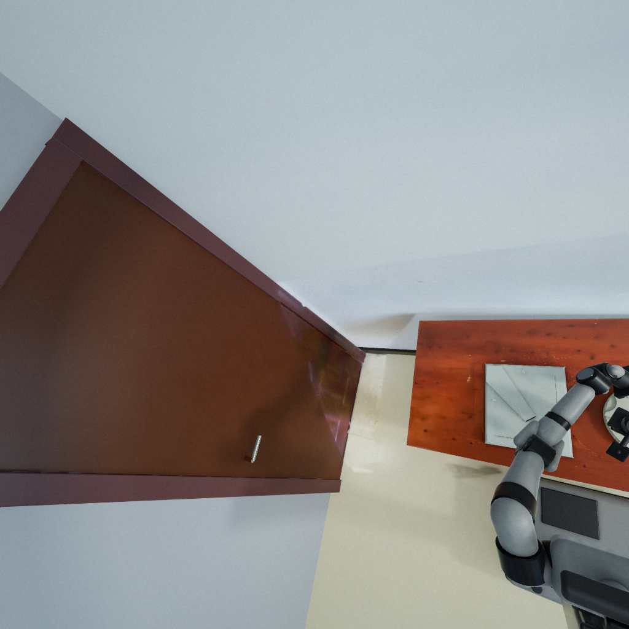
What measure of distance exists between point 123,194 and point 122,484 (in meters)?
0.940

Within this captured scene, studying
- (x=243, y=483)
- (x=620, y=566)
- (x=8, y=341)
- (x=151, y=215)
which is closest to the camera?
(x=620, y=566)

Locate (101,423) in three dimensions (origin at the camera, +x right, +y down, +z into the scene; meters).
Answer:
(-0.662, 0.338, 0.981)

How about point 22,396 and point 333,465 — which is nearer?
point 22,396

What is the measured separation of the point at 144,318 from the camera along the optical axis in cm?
109.2

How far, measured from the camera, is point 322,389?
6.631 ft

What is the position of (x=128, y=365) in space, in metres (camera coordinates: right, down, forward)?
(-0.617, 0.170, 1.047)

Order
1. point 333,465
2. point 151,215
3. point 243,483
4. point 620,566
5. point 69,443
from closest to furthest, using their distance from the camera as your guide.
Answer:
1. point 620,566
2. point 69,443
3. point 151,215
4. point 243,483
5. point 333,465

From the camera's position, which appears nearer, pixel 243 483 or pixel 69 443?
pixel 69 443

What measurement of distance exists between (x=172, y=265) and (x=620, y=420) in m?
1.539

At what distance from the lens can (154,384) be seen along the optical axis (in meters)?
1.121

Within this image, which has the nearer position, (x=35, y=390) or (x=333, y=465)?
(x=35, y=390)

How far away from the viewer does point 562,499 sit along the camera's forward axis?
1.439 metres

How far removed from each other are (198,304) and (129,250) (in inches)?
12.40

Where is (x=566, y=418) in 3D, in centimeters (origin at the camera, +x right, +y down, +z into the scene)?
(72.7, 30.0, 91.2)

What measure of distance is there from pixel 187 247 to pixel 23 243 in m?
0.488

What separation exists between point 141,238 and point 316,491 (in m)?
1.706

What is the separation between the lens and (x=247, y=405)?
1487mm

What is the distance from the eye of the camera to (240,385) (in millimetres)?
1452

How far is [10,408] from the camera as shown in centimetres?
81.0

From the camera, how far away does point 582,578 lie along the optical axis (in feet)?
1.848

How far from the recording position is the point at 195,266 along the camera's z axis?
1.255 metres

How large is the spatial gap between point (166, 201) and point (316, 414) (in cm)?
142.2
